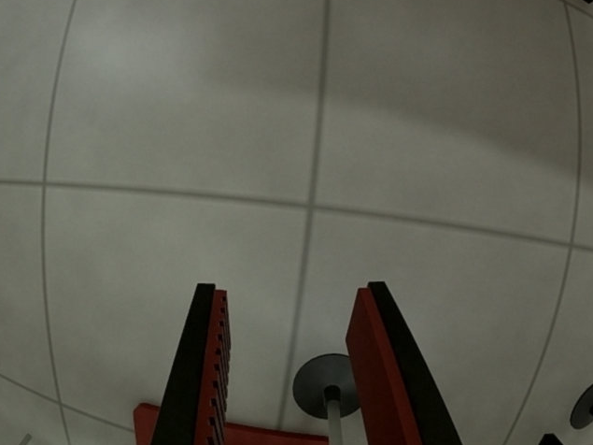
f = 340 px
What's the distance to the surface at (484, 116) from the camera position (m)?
0.58 metres.

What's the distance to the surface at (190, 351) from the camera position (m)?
0.06 metres.

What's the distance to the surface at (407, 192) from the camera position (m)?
0.60 metres.

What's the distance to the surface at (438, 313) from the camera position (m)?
0.61 metres.

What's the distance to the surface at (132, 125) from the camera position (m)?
0.60 metres.

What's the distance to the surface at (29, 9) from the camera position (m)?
0.58 metres.

